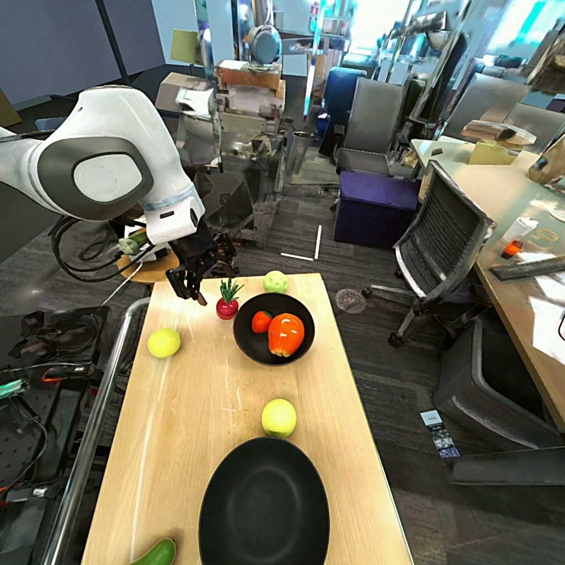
The yellow ball at (x=277, y=420) is at a depth of 38.4cm.
The red radish toy at (x=230, y=307) is at a depth of 52.1cm.
The surface at (x=361, y=491) is at a depth of 38.0cm.
The orange-red toy apple at (x=292, y=335) is at a depth of 46.8cm.
